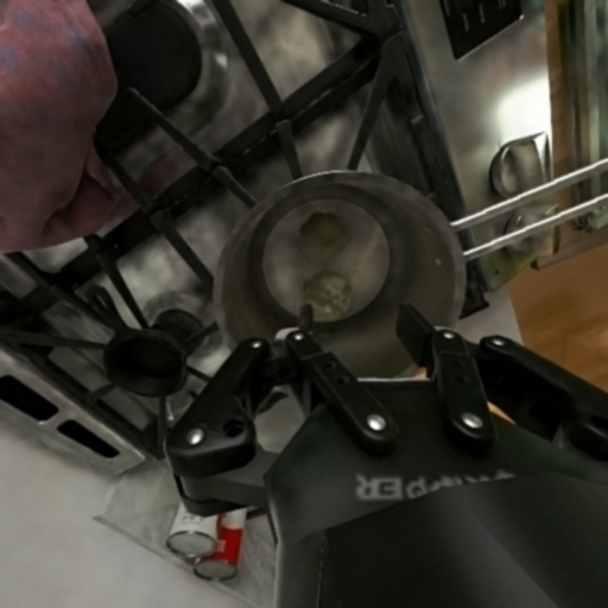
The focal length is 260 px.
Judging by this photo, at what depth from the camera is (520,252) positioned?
0.946 feet

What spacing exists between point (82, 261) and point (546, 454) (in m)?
0.402

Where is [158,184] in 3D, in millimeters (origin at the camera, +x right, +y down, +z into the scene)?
(-171, -140, 311)

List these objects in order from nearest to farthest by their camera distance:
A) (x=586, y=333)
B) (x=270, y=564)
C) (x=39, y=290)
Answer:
(x=39, y=290), (x=270, y=564), (x=586, y=333)

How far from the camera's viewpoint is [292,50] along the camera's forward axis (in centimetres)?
26.1

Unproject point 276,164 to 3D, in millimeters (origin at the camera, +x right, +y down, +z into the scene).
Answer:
(-32, -160, 304)

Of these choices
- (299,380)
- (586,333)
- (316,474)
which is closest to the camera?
(316,474)

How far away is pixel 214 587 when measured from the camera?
0.482 meters

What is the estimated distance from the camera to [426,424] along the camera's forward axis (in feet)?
0.255

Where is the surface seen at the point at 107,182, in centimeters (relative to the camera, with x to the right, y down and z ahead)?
(-18.2, -11.3, 24.5)

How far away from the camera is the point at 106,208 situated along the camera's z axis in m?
0.264

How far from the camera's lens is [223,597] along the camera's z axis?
488 mm

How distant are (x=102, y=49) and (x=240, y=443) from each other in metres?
0.285

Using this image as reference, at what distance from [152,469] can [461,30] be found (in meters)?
0.700

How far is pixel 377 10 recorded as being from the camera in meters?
0.196

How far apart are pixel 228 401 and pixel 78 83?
0.829ft

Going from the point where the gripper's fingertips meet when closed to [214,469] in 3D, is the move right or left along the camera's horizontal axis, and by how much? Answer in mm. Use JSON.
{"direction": "left", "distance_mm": 55}

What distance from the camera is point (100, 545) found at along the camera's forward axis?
0.372 meters

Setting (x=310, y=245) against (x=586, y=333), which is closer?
(x=310, y=245)

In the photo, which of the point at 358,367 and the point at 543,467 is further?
the point at 358,367

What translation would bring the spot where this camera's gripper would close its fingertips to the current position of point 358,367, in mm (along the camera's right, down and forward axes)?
(19, 51, 76)

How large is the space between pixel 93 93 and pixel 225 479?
0.911ft

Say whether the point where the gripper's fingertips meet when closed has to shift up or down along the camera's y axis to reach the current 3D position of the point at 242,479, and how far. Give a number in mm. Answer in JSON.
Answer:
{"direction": "down", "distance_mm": 38}

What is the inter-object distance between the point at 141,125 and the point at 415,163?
11.04 inches

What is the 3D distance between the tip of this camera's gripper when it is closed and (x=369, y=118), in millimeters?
177

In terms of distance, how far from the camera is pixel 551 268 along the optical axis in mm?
1291
